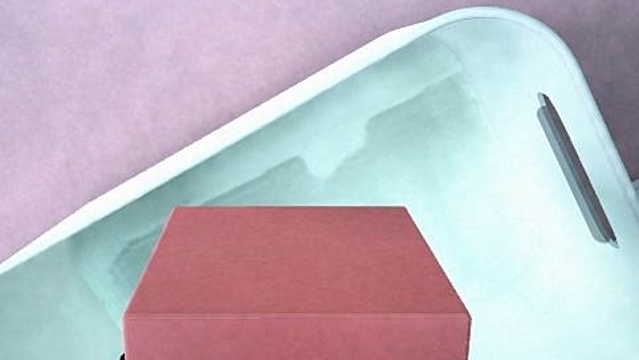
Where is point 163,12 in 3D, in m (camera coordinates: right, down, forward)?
(-0.077, -0.082, 0.291)

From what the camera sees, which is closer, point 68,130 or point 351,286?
point 351,286

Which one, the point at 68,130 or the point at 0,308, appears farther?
the point at 68,130

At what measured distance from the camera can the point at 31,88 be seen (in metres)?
0.30

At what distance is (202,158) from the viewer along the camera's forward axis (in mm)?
201

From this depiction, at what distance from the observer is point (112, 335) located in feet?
1.04

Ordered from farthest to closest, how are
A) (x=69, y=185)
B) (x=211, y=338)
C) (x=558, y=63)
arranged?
(x=69, y=185), (x=558, y=63), (x=211, y=338)

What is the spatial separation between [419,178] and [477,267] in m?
0.06

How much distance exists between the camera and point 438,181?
0.32m

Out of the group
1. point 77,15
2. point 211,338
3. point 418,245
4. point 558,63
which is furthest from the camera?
point 77,15

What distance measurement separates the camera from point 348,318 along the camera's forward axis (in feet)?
0.41

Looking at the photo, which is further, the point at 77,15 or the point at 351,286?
the point at 77,15

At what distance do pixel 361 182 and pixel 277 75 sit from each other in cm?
7.1

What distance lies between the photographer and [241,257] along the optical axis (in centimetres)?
15.1

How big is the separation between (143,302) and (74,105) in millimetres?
204

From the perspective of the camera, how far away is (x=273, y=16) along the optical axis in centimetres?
29.6

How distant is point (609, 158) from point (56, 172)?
255 millimetres

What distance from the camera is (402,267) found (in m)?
0.15

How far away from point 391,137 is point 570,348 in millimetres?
125

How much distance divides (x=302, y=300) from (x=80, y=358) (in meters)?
0.20

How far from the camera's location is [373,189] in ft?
1.06

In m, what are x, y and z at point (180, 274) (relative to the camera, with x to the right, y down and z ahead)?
(-0.032, 0.022, 0.141)

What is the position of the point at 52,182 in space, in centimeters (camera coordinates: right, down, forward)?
(-14.1, 0.1, 31.2)
